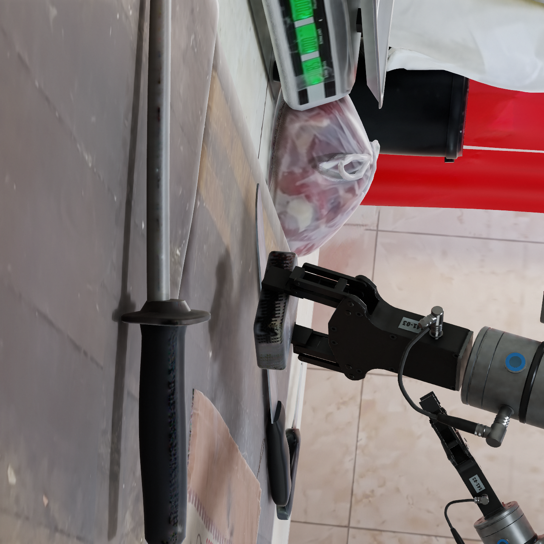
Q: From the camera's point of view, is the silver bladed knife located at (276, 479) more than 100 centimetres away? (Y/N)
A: Y
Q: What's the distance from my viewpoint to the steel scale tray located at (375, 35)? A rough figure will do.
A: About 126 centimetres
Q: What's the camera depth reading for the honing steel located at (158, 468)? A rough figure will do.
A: About 72 centimetres
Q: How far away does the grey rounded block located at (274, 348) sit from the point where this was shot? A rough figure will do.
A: About 97 centimetres
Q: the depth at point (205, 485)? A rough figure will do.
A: About 99 centimetres
